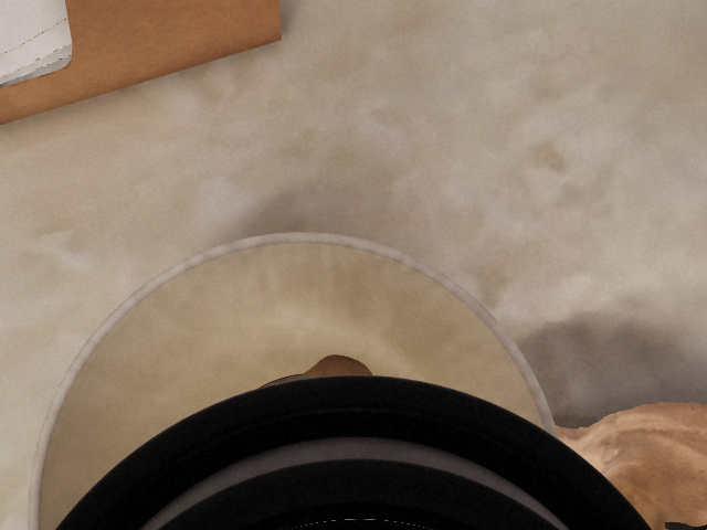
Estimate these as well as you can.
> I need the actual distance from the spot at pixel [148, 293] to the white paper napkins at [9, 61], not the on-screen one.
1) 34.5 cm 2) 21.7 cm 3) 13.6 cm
3
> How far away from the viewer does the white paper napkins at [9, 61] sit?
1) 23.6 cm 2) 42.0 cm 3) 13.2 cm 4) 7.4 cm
1
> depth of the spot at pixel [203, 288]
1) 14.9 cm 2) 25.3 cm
1
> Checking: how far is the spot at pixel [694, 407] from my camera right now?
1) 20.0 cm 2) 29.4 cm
1
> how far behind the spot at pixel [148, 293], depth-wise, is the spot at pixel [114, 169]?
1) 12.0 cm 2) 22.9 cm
1
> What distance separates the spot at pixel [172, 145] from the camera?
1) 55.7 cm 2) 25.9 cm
2
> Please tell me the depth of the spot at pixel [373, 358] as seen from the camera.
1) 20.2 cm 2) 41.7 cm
1
